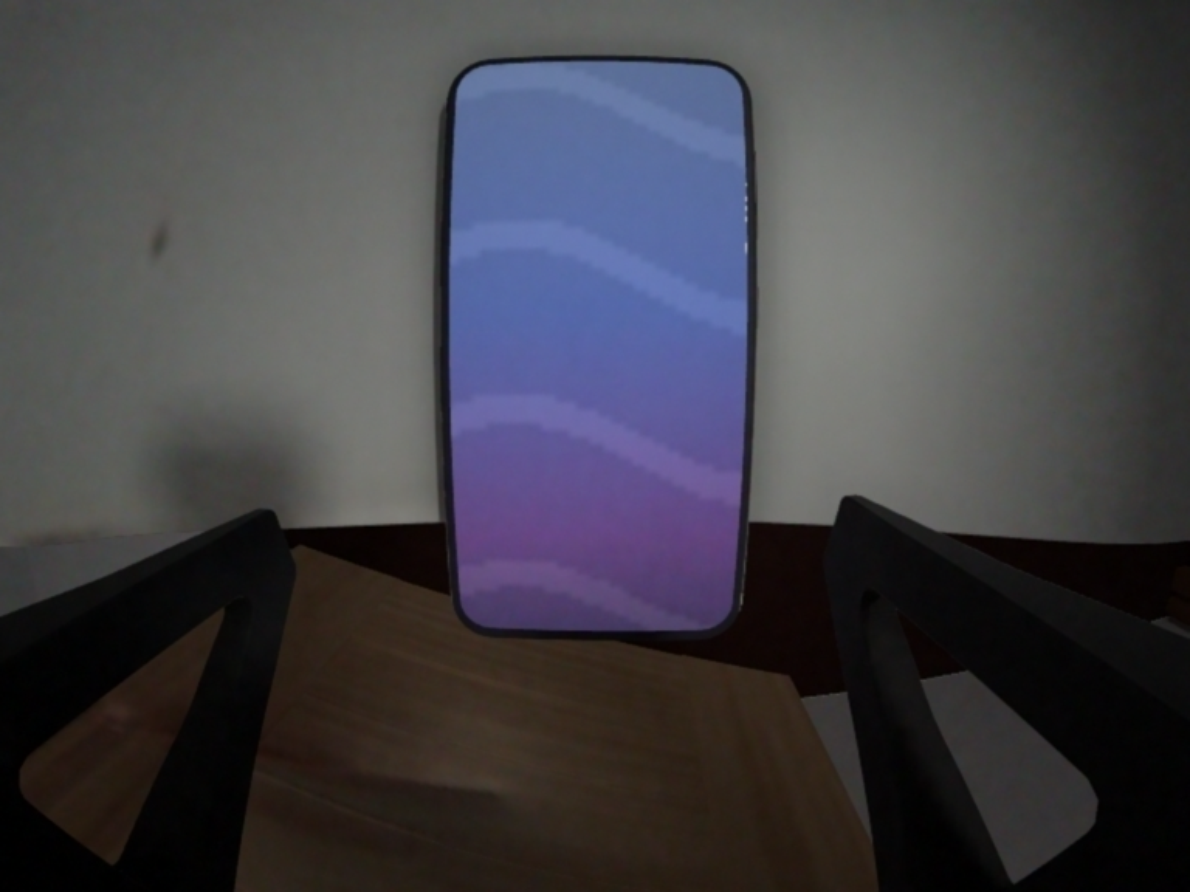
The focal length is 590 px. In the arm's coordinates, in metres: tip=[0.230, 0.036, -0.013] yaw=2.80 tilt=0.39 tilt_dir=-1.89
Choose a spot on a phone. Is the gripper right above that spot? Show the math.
Phone: at (631, 219)
Going straight down, the gripper lands at: (564, 480)
Offset right in the image: about 0.014 m
Offset up in the image: about 0.056 m
Image right, in the arm's axes = (cos(yaw), sin(yaw)) = (cos(2.80), sin(2.80)) = (-0.942, 0.335)
Image up, in the arm's axes = (-sin(yaw), cos(yaw)) = (-0.335, -0.942)
Move = offset right * image right + offset up * image up = 0.014 * (-0.942, 0.335) + 0.056 * (-0.335, -0.942) = (-0.032, -0.048) m
New position = tip + move = (0.230, 0.036) + (-0.032, -0.048) = (0.198, -0.012) m
Length of the move = sqrt((-0.032)^2 + (-0.048)^2) = 0.058 m
Lined up (within 0.02 m)? 0.058 >= 0.02, so no
